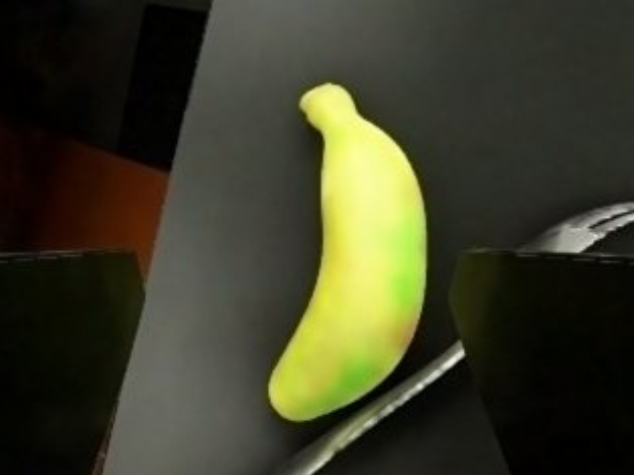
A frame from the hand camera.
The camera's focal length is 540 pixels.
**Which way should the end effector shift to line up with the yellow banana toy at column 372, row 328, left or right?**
Right

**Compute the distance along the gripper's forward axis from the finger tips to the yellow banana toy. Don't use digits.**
Nineteen millimetres

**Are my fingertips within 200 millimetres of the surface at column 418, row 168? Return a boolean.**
True

